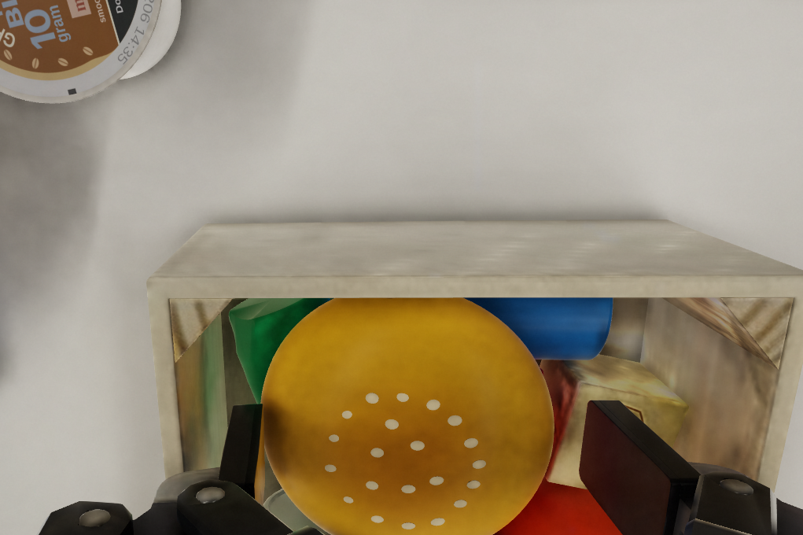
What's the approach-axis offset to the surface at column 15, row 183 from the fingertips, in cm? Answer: Approximately 4.1 cm
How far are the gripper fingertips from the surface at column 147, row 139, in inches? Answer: Approximately 4.2 in
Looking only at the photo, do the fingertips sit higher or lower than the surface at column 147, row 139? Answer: Lower
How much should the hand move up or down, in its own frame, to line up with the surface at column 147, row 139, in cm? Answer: Up 6.7 cm
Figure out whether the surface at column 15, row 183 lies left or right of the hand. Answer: Left
